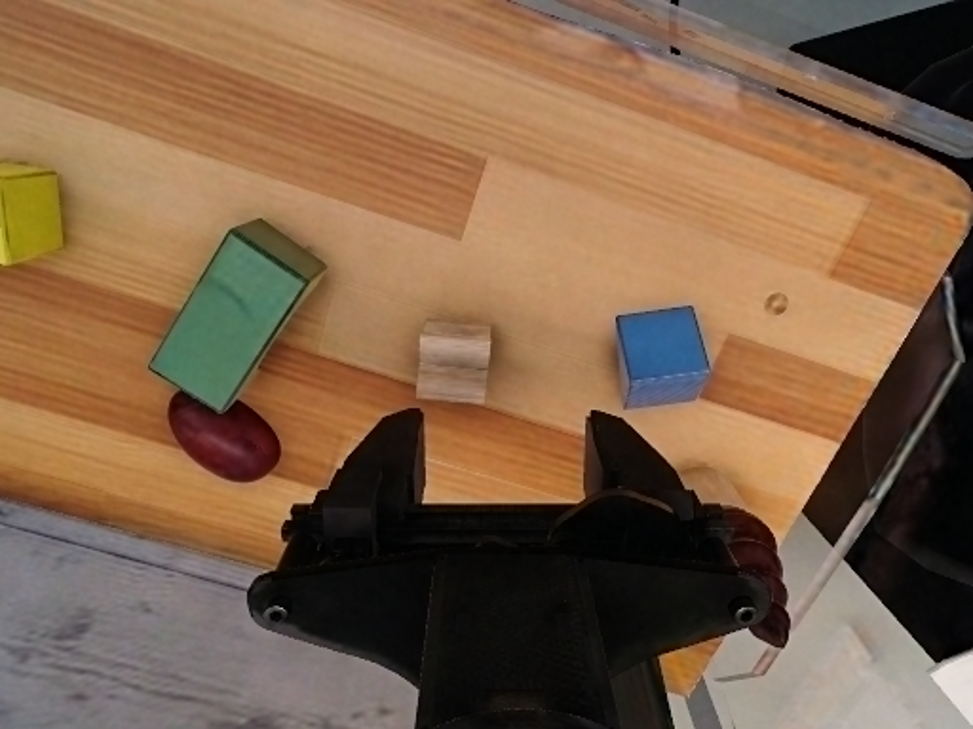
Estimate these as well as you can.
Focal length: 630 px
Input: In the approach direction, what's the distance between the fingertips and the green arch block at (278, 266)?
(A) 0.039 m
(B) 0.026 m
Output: A
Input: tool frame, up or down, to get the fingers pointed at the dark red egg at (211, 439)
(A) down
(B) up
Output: A
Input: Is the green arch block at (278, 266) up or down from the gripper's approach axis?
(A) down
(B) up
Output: B
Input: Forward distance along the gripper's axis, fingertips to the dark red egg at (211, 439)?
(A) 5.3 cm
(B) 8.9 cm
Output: A
